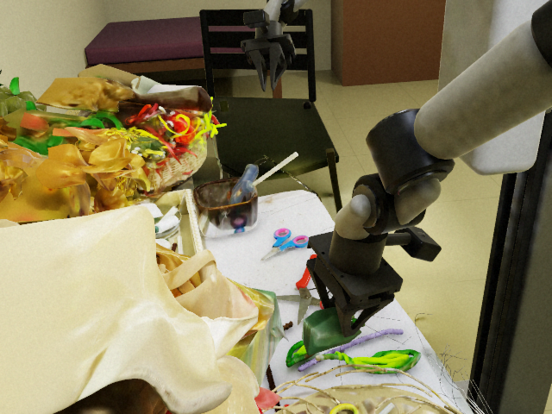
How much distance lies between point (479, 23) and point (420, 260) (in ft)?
5.159

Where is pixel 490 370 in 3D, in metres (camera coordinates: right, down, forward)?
(0.413, 0.315, 1.073)

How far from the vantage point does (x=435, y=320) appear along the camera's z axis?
6.152ft

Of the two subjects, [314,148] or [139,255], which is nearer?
[139,255]

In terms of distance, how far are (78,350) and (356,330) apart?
34.1 centimetres

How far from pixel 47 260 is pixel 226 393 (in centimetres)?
19.2

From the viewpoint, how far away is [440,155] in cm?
45.6

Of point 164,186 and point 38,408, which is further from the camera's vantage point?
point 164,186

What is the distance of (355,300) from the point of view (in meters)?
0.572

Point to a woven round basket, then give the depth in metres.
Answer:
[417,403], 0.664 metres

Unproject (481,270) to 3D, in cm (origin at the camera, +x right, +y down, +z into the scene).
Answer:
(77.8, 24.0, 210.8)

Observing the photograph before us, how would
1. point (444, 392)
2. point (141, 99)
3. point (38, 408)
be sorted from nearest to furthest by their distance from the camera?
point (38, 408), point (444, 392), point (141, 99)

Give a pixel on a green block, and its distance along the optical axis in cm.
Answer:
(324,335), 64.1 cm

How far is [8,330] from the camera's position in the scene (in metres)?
0.428

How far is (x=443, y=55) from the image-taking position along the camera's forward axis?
82.1 centimetres

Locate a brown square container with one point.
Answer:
(229, 217)

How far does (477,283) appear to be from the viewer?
6.694ft

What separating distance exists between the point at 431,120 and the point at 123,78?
3.236ft

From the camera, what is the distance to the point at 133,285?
0.487 metres

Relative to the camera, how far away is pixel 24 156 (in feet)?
2.797
